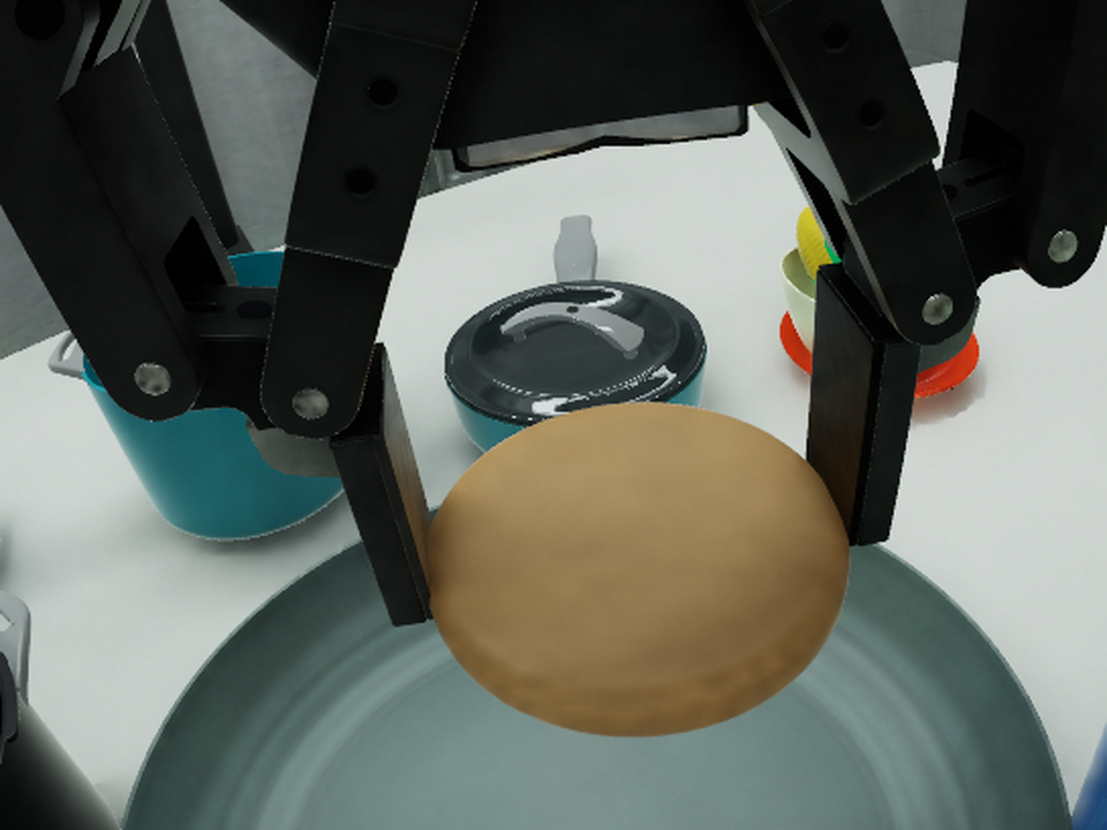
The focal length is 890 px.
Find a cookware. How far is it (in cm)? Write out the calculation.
Pixel: (573, 325)
Edges: (445, 372), (700, 324)
Size in pixels = √((700 − 445)² + (372 − 324)²) = 259 px
Physical size ≈ 11.0 cm
Depth = focal length × physical size ÷ size in pixels = 890 × 11.0 ÷ 259 = 37.8 cm
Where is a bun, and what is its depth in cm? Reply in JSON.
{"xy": [606, 632], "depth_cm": 11.7}
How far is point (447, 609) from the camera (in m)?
0.12
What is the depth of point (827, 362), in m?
0.12
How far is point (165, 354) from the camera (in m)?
0.10
